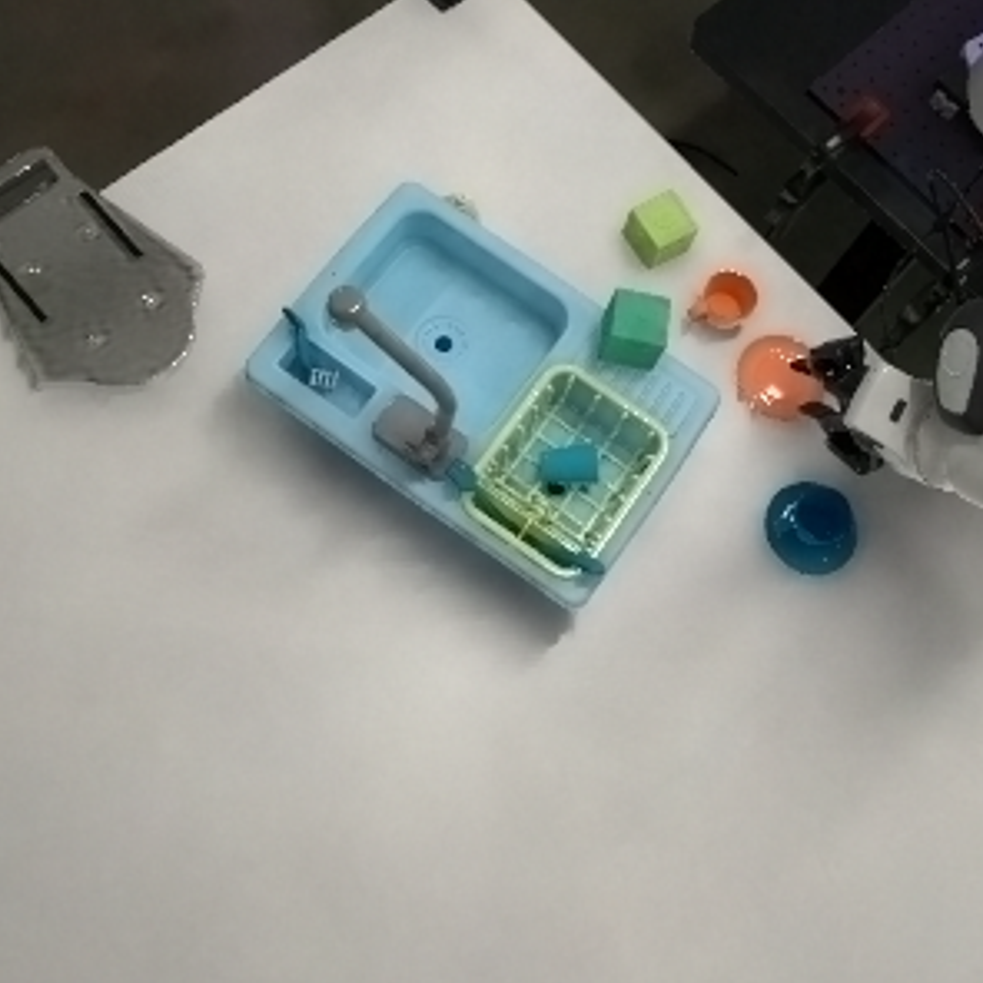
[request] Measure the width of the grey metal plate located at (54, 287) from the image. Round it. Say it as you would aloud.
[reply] Sixteen centimetres.
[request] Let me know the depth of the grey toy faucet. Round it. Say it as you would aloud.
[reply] One hundred thirteen centimetres.
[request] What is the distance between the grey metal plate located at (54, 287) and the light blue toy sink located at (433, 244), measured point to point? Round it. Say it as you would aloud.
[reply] Thirty-eight centimetres.
